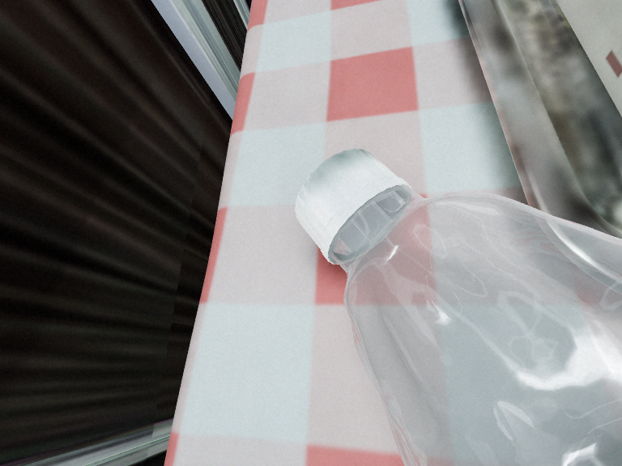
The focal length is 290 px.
What's the camera depth reading for the spot at pixel x=564, y=120?
1. 61 millimeters 2. 101 millimeters
Answer: 2
The spot at pixel x=521, y=93: less than 44 millimeters from camera?
1. Yes 2. No
Answer: 2
Camera distance of the spot at pixel x=594, y=148?
1. 206 millimeters 2. 94 millimeters
Answer: 2
Find the distance between the spot at pixel x=360, y=190 and the camera.
1. 64 millimeters 2. 37 millimeters
Answer: 1
In terms of distance to the camera, which is greater: the spot at pixel x=301, y=196 or the spot at pixel x=561, y=56?
1. the spot at pixel x=561, y=56 2. the spot at pixel x=301, y=196
Answer: 1
